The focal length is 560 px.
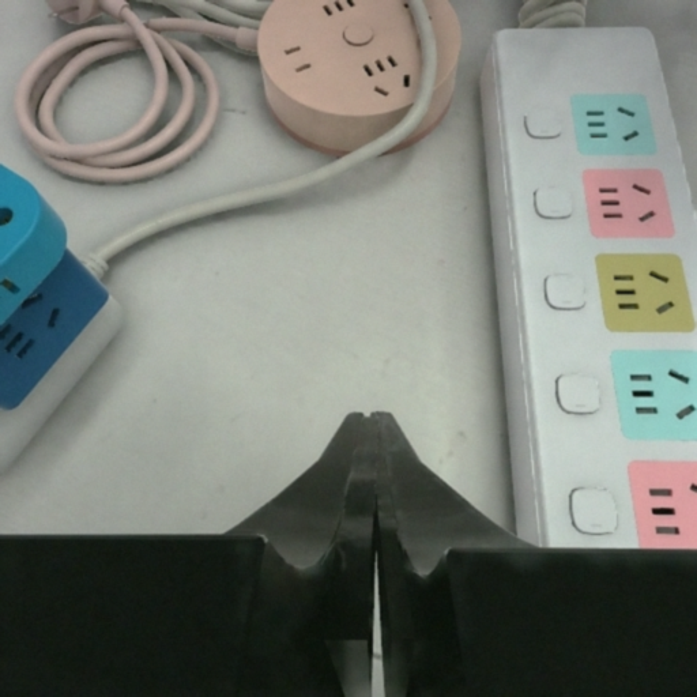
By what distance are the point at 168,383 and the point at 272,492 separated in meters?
0.07

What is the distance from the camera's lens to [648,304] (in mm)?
219

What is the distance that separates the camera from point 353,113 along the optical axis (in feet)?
0.85

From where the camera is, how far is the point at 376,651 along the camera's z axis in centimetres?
20.7

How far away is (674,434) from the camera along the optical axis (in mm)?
200

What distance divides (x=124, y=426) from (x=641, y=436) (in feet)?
0.68

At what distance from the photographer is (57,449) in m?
0.24

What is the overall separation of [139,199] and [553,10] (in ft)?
0.76

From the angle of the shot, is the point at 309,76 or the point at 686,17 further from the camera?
the point at 686,17

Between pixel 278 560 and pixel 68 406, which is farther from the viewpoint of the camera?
pixel 68 406

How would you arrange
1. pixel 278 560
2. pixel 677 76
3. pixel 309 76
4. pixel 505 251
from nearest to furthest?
pixel 278 560, pixel 505 251, pixel 309 76, pixel 677 76

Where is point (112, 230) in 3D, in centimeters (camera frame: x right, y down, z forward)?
(-11.7, -5.8, 27.6)

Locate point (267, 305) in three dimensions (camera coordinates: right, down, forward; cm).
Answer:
(-3.8, -2.0, 25.8)

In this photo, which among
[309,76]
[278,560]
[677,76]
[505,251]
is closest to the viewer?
[278,560]

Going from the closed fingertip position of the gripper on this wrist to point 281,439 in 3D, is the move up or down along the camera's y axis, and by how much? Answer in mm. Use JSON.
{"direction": "down", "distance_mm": 24}

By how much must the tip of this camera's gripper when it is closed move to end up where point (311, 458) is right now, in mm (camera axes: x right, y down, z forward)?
(-21, 32, 94)

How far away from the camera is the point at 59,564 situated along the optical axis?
0.099 ft

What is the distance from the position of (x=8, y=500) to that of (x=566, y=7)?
1.140 ft

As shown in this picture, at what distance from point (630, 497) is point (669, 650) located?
0.19 m

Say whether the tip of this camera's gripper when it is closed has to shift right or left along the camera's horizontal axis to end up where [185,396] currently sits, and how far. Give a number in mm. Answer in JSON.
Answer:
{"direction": "left", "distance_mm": 76}

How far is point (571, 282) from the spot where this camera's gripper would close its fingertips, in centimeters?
12.4

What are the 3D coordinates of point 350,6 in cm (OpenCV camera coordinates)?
(0.1, -17.8, 28.9)

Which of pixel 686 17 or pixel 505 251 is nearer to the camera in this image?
pixel 505 251

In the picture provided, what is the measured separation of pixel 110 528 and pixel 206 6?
0.28 metres

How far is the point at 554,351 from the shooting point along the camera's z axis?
0.21 m

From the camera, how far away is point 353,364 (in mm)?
247

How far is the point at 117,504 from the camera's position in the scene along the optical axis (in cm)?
22.9
